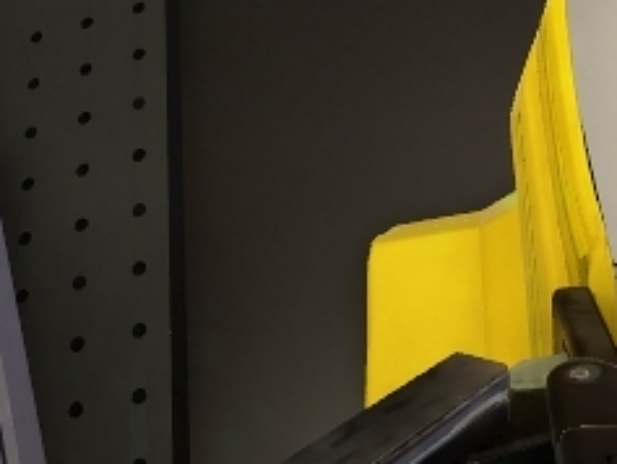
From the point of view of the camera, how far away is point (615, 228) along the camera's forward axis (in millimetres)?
1022

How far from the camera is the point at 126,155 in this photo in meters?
0.362

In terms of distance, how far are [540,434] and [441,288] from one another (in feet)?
0.579

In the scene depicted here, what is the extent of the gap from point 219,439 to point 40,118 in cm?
16.7

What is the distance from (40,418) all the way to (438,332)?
5.95 inches

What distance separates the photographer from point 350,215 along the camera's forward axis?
325 millimetres

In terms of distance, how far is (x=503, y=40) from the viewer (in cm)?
33.2

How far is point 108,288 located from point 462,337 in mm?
141

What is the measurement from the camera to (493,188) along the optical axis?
1.008 feet

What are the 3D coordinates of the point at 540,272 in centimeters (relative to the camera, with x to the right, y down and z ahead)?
(5.5, 1.0, 19.3)

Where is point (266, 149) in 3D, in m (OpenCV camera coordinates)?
(-0.015, -0.033, 0.353)

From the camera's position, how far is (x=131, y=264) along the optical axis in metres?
0.338

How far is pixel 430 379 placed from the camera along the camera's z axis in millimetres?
115

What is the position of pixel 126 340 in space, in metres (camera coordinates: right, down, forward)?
(-0.066, 0.041, 0.325)

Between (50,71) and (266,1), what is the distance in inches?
3.92

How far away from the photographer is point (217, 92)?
0.375 meters

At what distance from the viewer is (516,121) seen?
21.5cm
